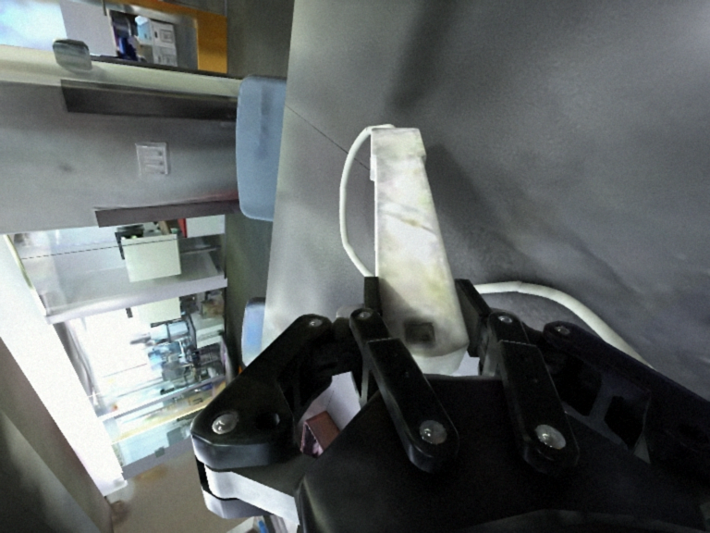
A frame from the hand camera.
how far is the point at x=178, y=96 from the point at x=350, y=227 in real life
My estimate is 136.2 cm.
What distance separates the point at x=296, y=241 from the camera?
Maybe 67.4 cm.
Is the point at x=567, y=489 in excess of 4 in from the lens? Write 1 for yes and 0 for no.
0
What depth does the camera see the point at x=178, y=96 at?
141.2 cm, roughly.
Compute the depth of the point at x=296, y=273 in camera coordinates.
Its depth is about 70.5 cm.
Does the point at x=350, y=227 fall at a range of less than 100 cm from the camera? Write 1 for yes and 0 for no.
1
